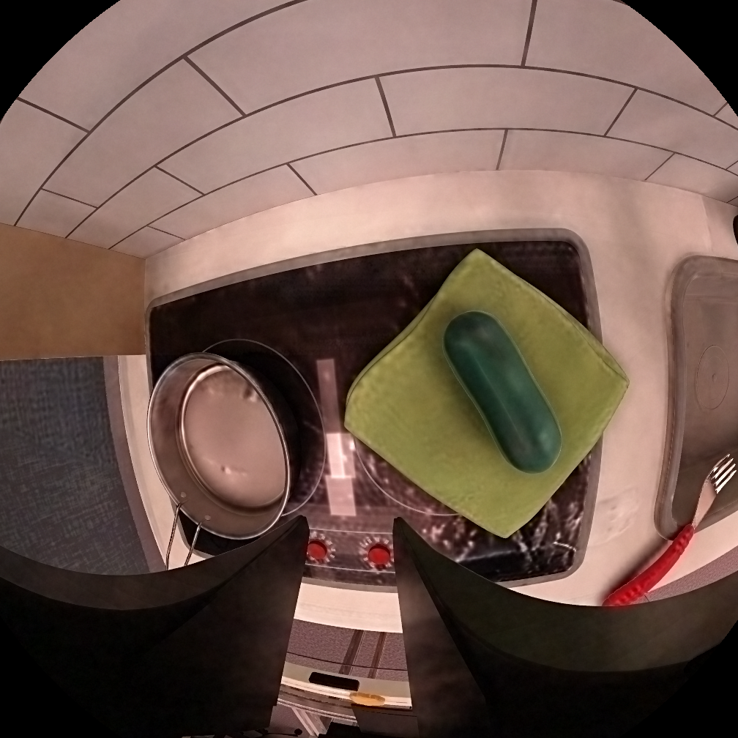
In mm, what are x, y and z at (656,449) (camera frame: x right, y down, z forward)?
(162, 45, 115)

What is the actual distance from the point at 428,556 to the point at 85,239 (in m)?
0.236

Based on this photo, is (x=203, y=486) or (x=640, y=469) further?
(x=203, y=486)

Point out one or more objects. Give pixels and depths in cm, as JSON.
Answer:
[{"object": "green toy vegetable", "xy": [479, 350], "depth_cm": 10.1}, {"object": "fork", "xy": [627, 597], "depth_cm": 10.5}, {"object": "silver metal pot", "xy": [205, 447], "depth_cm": 16.7}]

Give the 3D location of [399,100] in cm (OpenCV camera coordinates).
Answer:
(1.1, -9.7, 8.1)

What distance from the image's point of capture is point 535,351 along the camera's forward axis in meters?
0.120

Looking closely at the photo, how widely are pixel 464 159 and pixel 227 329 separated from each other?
154 mm

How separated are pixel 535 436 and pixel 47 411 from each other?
0.358m

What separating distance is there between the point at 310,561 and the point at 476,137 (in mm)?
239

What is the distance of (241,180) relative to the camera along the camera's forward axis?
12.1 cm

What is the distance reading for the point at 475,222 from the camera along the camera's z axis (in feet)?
0.434

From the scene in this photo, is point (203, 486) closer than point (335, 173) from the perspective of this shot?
No

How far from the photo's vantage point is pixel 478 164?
124 millimetres

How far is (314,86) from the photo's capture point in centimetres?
7.1

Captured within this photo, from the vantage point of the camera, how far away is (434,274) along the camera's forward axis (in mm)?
134

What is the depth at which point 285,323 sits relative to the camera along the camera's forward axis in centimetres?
15.2

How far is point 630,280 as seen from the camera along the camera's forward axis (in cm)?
11.5

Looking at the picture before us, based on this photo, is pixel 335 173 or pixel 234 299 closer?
pixel 335 173
